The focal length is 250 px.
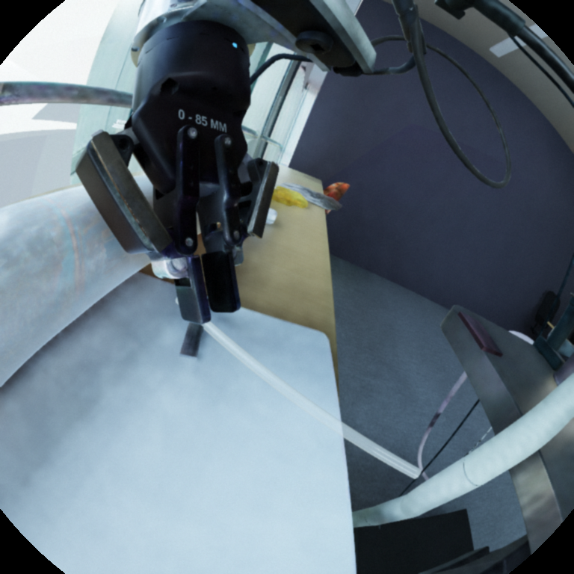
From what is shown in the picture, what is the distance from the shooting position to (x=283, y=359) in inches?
5.72

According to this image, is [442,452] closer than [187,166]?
No

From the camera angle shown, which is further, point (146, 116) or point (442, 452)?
point (442, 452)

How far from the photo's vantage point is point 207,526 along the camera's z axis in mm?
53

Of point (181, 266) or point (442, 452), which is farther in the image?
point (442, 452)

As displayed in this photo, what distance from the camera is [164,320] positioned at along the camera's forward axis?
0.14 meters

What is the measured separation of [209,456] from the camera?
7.9 cm

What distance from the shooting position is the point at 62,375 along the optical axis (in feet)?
0.25

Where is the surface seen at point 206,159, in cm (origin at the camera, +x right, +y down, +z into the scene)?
(-4.4, -7.0, 12.1)

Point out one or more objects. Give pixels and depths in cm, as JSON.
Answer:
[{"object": "drinking straw", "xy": [254, 367], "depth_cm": 12.6}]

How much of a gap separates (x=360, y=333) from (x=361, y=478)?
96.8cm

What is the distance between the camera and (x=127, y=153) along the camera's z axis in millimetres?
81

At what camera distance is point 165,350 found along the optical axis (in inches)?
4.66

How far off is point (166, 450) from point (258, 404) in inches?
1.95

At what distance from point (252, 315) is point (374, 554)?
0.71 meters

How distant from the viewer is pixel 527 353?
0.418ft

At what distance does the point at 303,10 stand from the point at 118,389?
20.1cm

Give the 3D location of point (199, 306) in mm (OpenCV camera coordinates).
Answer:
(-45, 10, 123)
